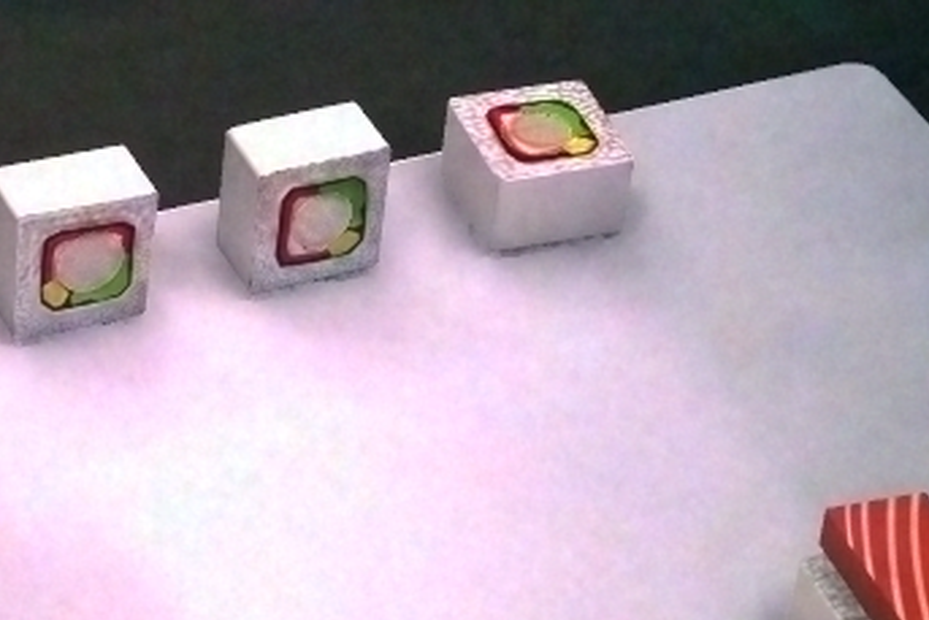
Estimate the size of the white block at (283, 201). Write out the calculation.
Actual span: about 4.3 cm
Endpoints: (219, 215), (386, 179)
Apparent span = sqrt((386 - 219)^2 + (215 - 179)^2) = 171 px
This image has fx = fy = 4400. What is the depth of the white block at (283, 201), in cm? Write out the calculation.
Depth = focal length * actual span / apparent span = 4400 * 4.3 / 171 = 110.6 cm
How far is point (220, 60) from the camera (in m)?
1.18
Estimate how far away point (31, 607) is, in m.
1.00
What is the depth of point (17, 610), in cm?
100.4
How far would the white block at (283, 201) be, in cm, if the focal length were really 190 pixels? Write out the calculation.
Depth = focal length * actual span / apparent span = 190 * 4.3 / 171 = 4.8 cm
